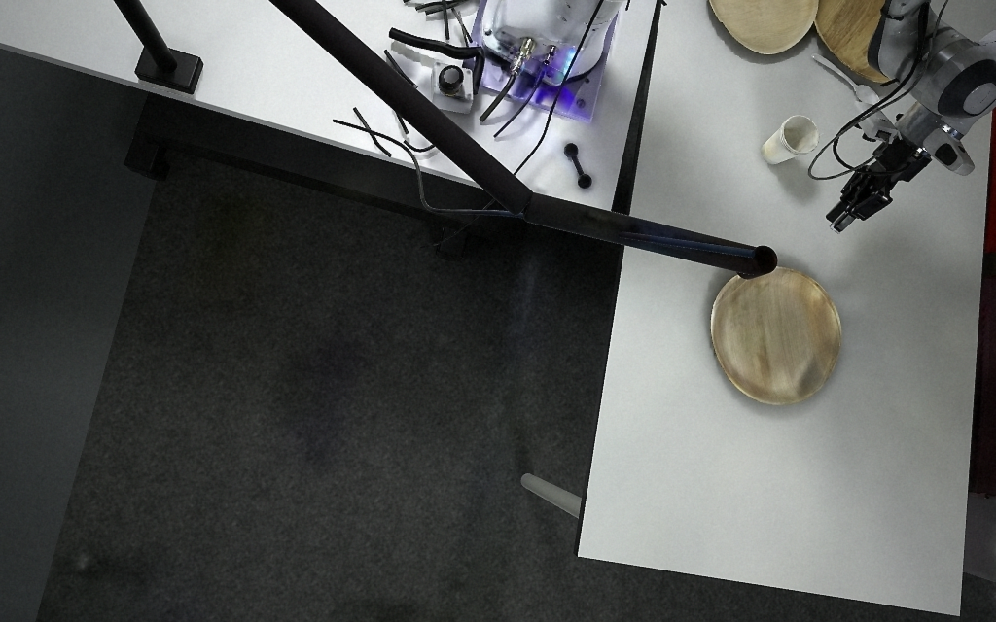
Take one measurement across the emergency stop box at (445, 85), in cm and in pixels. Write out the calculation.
Real size ≈ 7.2 cm
Edges: (431, 83), (472, 91)
Apparent size = √((472 - 431)² + (91 - 83)²) = 42 px
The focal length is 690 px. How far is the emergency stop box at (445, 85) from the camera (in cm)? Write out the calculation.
Distance from the camera = focal length · real size / apparent size = 690 · 7.2 / 42 = 118.3 cm
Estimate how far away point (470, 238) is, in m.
1.978
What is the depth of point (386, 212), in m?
1.948
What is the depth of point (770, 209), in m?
1.326
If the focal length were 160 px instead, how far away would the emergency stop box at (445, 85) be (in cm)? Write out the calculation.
Distance from the camera = focal length · real size / apparent size = 160 · 7.2 / 42 = 27.4 cm
